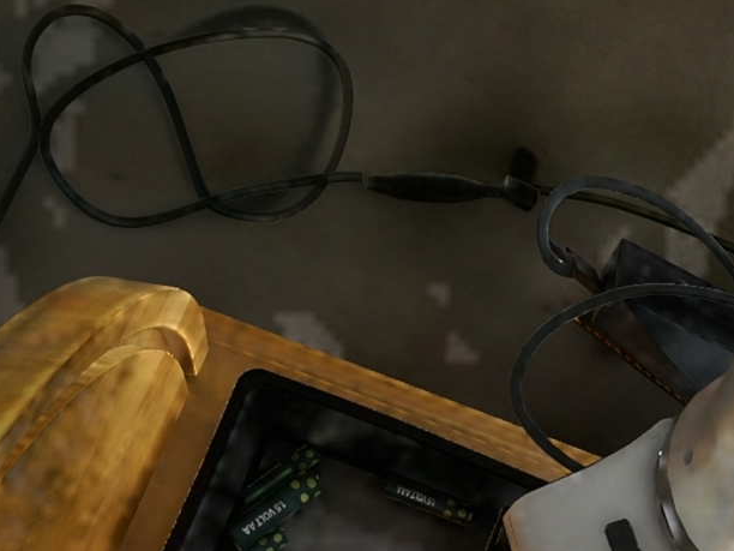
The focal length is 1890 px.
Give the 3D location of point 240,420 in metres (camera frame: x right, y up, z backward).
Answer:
(-0.060, -0.069, -0.907)

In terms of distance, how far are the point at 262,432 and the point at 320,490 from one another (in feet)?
0.138

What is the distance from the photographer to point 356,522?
0.934 metres

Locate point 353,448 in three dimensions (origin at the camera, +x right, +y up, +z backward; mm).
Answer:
(-7, -85, -935)

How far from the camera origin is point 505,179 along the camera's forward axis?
183.3 cm

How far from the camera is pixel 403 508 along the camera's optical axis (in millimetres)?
938

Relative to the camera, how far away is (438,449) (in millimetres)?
901

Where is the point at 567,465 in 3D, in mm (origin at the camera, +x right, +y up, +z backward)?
(74, -70, -697)

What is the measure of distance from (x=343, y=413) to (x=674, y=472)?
0.295 m

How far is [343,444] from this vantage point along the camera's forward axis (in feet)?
3.068

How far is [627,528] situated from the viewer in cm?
64.2

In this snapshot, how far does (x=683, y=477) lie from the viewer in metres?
0.630

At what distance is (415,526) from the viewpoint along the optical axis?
3.066 ft

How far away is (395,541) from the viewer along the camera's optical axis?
3.055 feet
